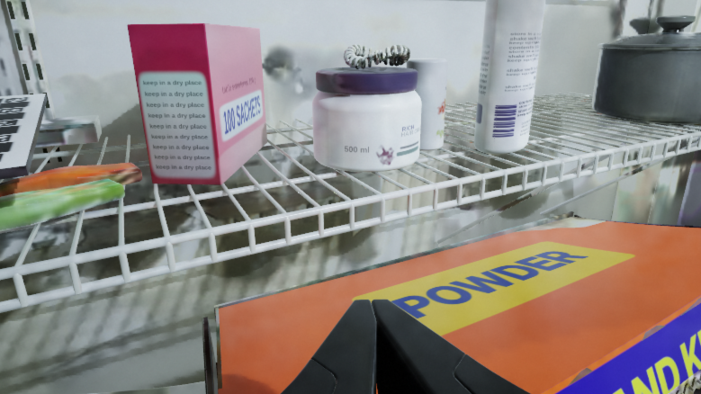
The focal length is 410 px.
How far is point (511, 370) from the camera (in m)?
0.12
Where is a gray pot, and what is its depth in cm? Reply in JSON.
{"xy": [698, 94], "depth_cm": 52.6}
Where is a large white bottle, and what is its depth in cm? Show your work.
Pixel: (501, 135)
Opposite edges: (482, 40), (539, 45)
Apparent span = sqrt((539 - 482)**2 + (45 - 40)**2) = 57 px
Physical span ~ 6.0 cm
Distance = focal length * physical span / apparent span = 410 * 6.0 / 57 = 43.2 cm
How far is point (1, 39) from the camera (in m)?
0.45
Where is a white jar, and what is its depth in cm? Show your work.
Pixel: (371, 143)
Opposite edges: (313, 131), (420, 130)
Apparent span = sqrt((420 - 313)**2 + (131 - 130)**2) = 107 px
Physical span ~ 9.9 cm
Distance = focal length * physical span / apparent span = 410 * 9.9 / 107 = 37.9 cm
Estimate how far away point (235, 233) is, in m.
0.63
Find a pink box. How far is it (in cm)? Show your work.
Pixel: (214, 67)
Opposite edges: (193, 23), (204, 184)
Apparent span = sqrt((204 - 193)**2 + (184 - 23)**2) = 161 px
Physical span ~ 12.6 cm
Distance = focal length * physical span / apparent span = 410 * 12.6 / 161 = 32.1 cm
